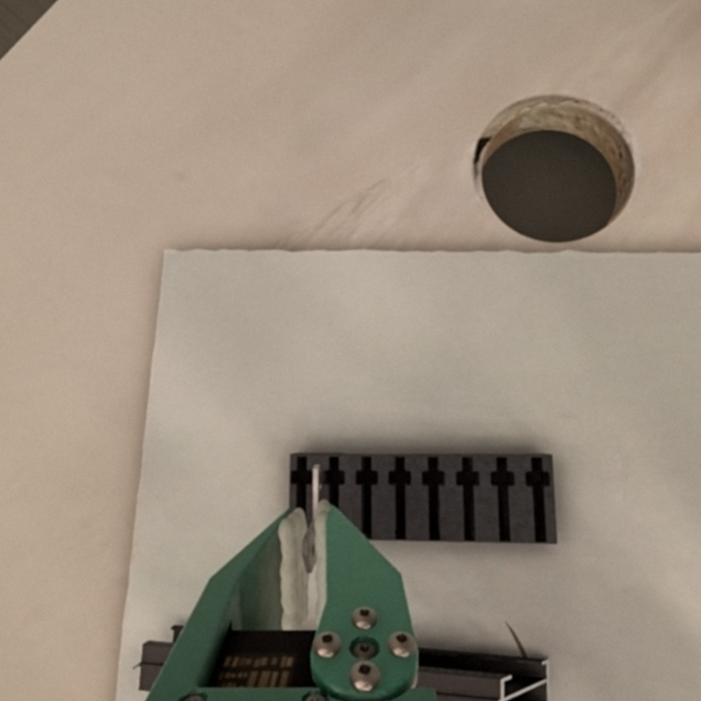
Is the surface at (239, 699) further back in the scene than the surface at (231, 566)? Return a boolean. False
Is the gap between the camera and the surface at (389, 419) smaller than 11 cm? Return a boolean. False
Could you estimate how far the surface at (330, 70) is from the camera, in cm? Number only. 26.7
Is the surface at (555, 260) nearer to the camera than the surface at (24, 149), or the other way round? surface at (555, 260)
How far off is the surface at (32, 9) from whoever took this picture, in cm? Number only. 133.5
